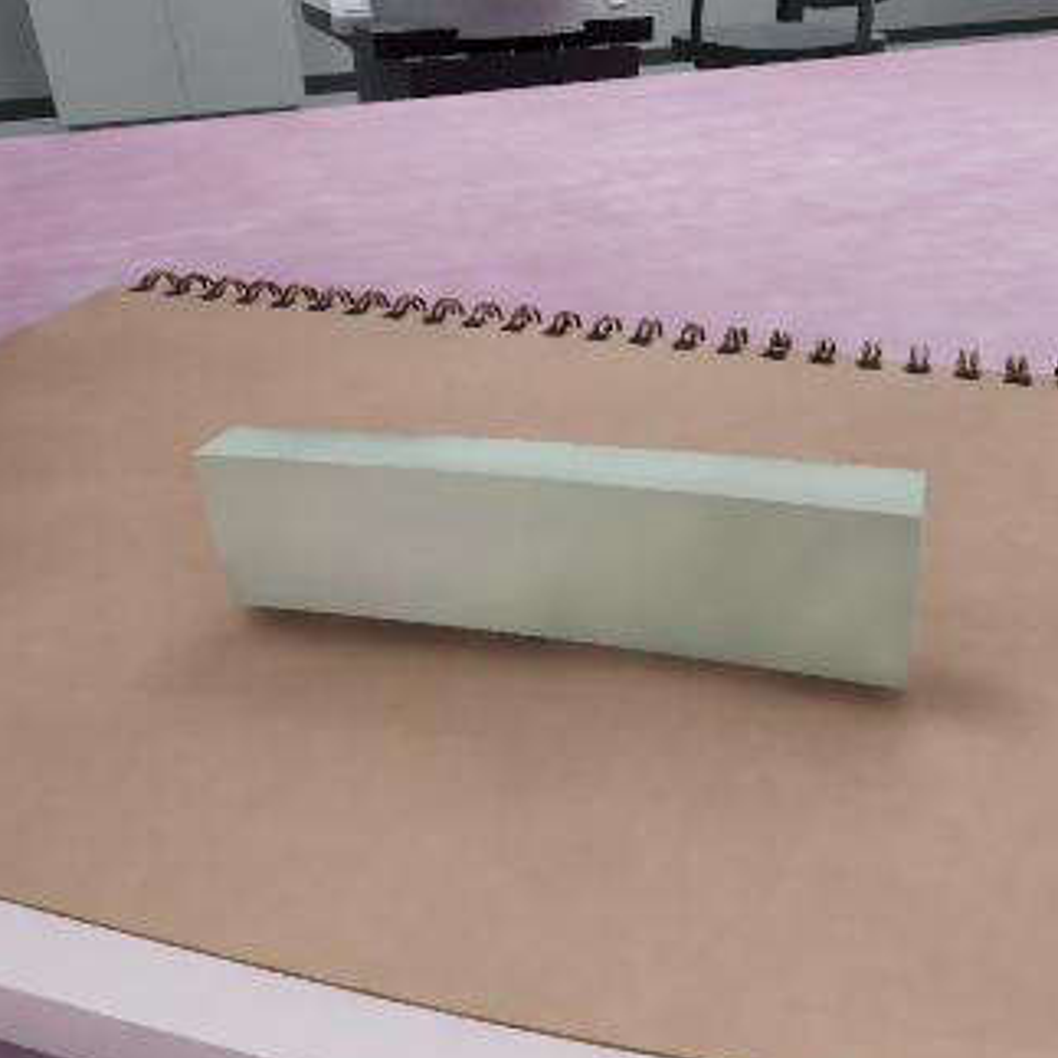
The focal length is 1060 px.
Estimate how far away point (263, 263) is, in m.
0.270
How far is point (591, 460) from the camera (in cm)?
10.8
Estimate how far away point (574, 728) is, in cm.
10.5
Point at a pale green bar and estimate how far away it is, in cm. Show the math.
Pixel: (270, 499)
Edges: (209, 516), (916, 580)
Apparent size = sqrt((916 - 209)^2 + (580 - 516)^2) = 710 px
Physical size ≈ 7.6 cm
Distance from the camera = focal length * physical size / apparent size = 1060 * 7.6 / 710 = 11.3 cm
